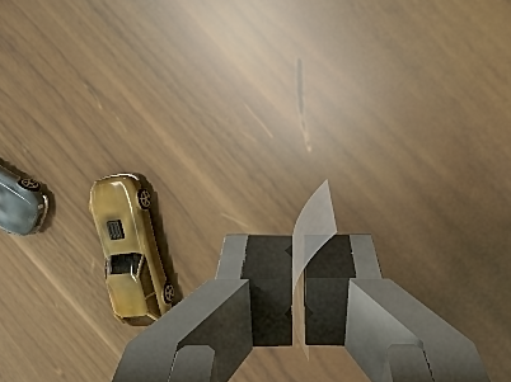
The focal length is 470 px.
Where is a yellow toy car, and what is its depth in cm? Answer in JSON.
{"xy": [127, 217], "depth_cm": 21.3}
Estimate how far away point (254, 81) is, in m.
0.197
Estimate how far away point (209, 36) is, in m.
0.197
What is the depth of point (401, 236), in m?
0.197
